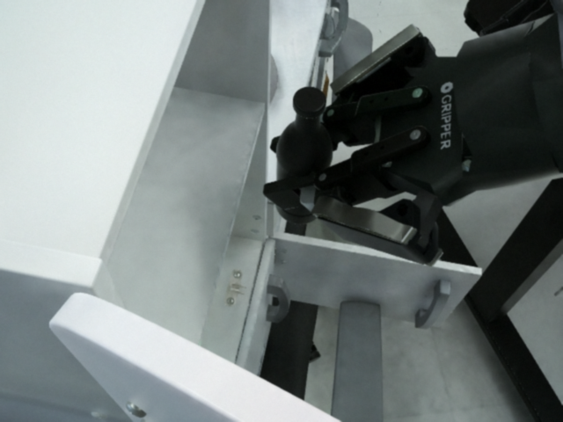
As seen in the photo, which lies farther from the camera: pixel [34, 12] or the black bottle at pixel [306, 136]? the black bottle at pixel [306, 136]
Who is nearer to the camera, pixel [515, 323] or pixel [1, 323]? pixel [1, 323]
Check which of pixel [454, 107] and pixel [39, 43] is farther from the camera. pixel [454, 107]
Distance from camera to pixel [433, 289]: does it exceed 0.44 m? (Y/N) Y
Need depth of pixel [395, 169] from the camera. 0.317 m
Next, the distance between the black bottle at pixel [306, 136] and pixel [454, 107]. 0.076 m
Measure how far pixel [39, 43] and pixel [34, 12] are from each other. 0.015 m
